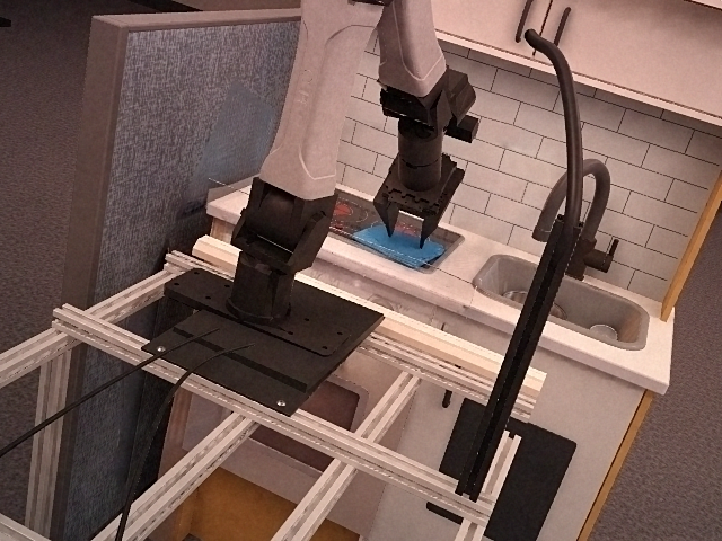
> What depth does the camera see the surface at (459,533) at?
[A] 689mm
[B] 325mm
A
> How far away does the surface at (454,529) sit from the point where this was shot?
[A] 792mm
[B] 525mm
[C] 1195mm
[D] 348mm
C
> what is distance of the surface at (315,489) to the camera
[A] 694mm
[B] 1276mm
A
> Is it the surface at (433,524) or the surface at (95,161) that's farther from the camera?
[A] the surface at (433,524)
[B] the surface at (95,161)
A
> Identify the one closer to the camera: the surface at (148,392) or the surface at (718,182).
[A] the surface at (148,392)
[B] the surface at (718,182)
B
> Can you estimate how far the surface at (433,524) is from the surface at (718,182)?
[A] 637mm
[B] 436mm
A
